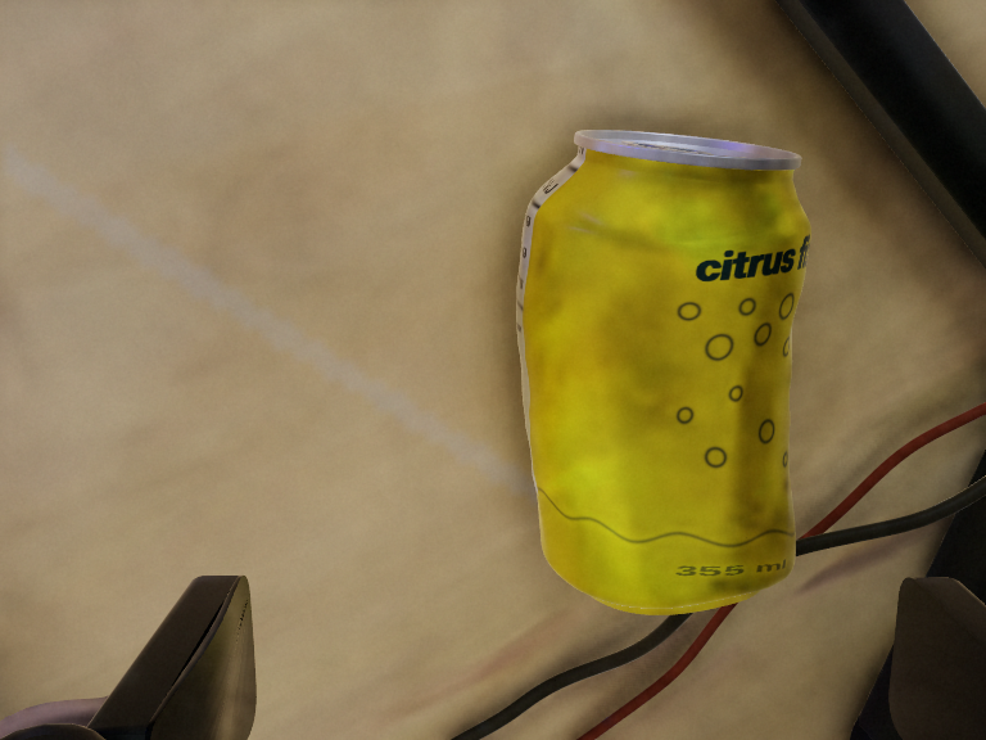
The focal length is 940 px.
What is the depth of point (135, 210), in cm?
23.0
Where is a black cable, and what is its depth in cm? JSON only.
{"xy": [492, 725], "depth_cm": 30.7}
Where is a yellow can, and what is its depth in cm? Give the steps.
Pixel: (647, 409)
Edges: (646, 615), (670, 133)
Apparent span = sqrt((670 - 646)^2 + (615 - 133)^2) = 483 px
Real span: about 11.8 cm
Distance from the camera = focal length * real span / apparent span = 940 * 11.8 / 483 = 23.0 cm
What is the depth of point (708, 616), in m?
0.32
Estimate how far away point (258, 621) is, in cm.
27.7
